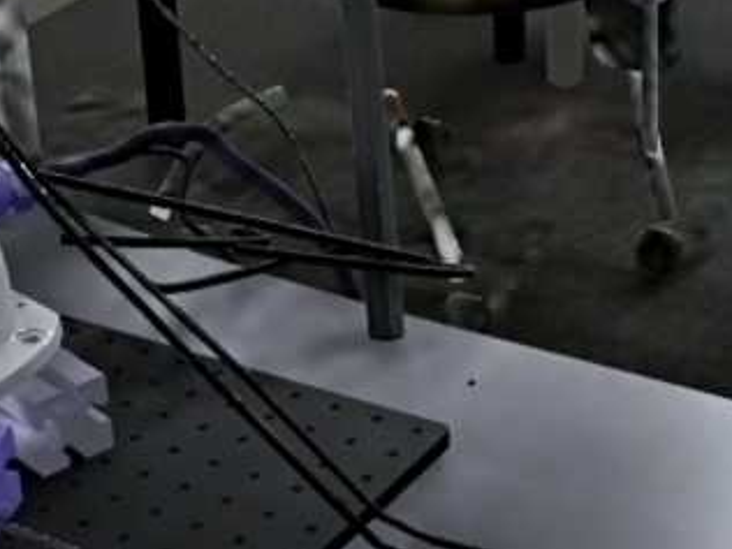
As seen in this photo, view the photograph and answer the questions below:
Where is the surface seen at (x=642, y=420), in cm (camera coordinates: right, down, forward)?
(14.6, 7.7, 118.8)

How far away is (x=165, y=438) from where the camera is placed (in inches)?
45.98

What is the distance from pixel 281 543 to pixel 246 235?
308mm

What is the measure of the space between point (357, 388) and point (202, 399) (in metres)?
0.09

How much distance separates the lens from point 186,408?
1.19 metres

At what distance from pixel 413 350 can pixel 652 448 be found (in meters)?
0.16

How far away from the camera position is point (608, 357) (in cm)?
271.9

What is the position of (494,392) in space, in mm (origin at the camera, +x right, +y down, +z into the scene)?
(70, 64, 1219)

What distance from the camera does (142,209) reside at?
10.286 ft

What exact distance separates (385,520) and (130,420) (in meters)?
0.18

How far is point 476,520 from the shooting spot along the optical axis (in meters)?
1.11

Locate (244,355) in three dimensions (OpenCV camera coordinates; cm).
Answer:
(-6.9, 4.6, 126.4)

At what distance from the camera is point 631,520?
43.53 inches

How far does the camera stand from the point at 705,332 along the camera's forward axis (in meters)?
2.77

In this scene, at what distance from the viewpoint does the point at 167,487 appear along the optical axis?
3.697 feet

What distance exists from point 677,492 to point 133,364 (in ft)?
1.02

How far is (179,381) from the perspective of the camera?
122.0cm
